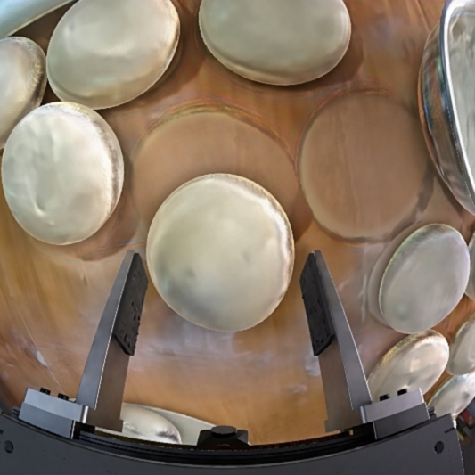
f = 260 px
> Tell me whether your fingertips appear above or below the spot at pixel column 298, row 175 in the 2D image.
The fingertips appear below the spot at pixel column 298, row 175 in the 2D image.
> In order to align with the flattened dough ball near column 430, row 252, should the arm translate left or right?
Right, as far as I can tell.
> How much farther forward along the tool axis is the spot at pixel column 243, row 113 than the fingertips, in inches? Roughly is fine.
Still 3 inches.
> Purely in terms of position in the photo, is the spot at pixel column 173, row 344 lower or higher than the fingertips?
The spot at pixel column 173, row 344 is lower in the photo.
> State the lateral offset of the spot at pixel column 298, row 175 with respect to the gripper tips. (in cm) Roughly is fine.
It's 5 centimeters right.
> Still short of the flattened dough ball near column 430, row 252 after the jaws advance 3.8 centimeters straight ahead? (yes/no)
No.
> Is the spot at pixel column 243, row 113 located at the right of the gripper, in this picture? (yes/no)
Yes.
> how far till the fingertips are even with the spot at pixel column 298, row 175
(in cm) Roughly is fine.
Approx. 7 centimeters.
